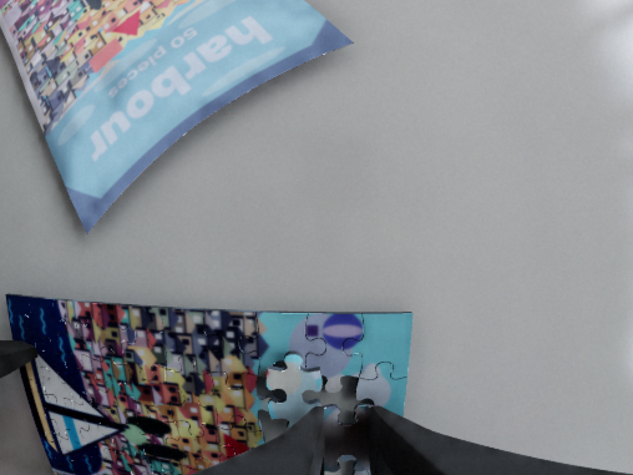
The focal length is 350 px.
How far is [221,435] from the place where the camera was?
97mm

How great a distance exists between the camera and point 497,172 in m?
0.09

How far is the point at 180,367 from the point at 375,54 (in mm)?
110

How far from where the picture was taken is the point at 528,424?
0.322 ft

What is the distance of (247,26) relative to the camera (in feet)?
0.29

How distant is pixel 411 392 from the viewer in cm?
9.8

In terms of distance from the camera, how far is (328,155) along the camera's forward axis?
0.309 ft

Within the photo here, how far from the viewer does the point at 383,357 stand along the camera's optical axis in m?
0.09

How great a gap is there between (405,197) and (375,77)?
3.6cm

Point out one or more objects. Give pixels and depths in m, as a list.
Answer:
- colourful puzzle packet [207, 38]: 0.087 m

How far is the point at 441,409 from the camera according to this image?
98mm

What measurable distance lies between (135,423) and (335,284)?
0.279ft

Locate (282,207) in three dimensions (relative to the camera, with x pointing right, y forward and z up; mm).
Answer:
(-9, 95, 8)

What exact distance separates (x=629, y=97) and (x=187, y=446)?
8.32 inches

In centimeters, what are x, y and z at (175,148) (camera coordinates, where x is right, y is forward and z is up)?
(-4.1, 9.5, 2.6)
